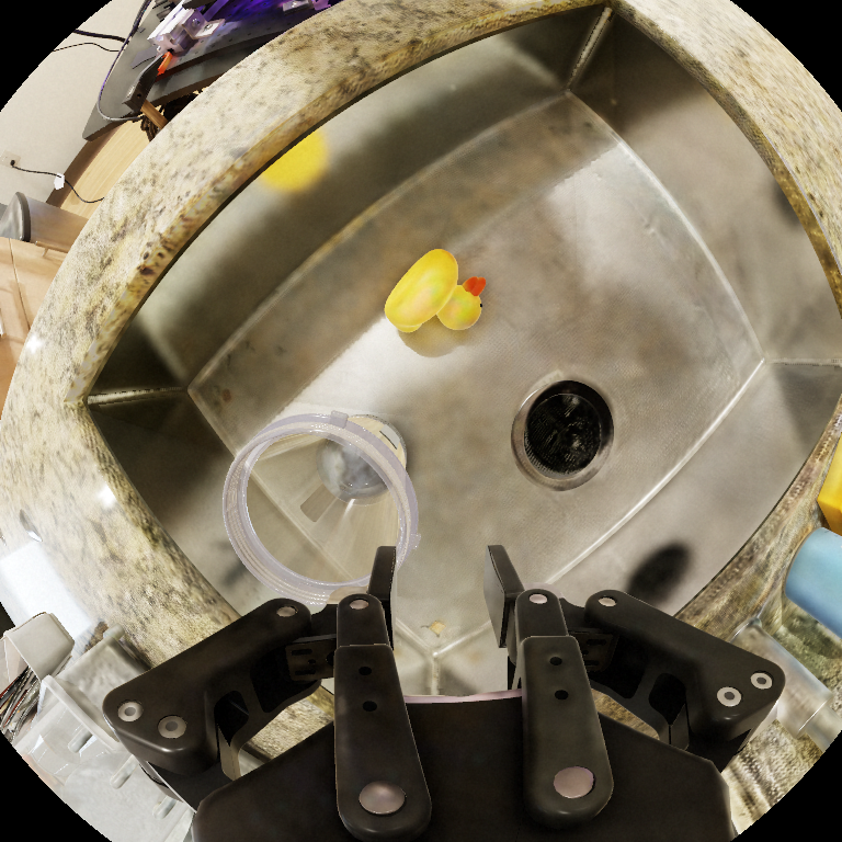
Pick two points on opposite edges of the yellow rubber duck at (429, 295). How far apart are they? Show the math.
Real size ≈ 6.8 cm
Opposite edges: (403, 276), (471, 325)
Size in the image = sqrt((471 - 403)^2 + (325 - 276)^2) = 84 px
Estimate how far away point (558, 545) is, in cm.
32.4
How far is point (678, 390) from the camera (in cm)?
30.2
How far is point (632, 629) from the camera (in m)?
0.07
